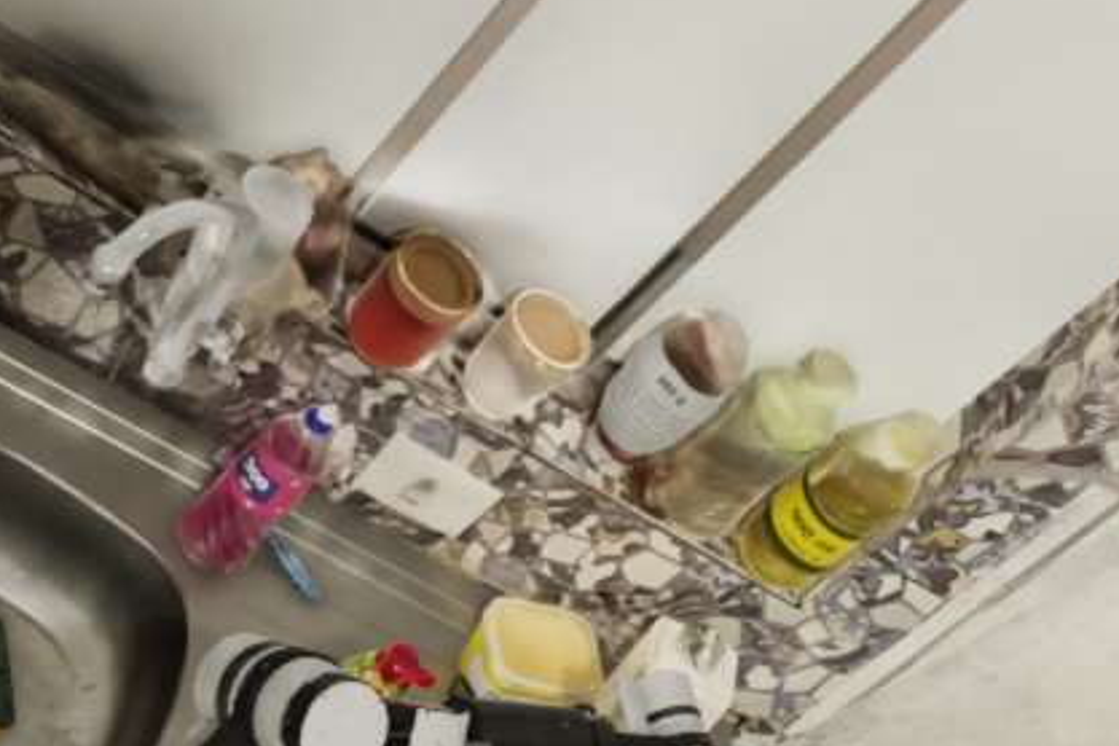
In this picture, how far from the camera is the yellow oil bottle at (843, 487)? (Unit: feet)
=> 7.5
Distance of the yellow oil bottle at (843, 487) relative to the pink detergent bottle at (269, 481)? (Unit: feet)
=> 1.6
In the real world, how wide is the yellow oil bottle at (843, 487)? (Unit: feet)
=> 0.3
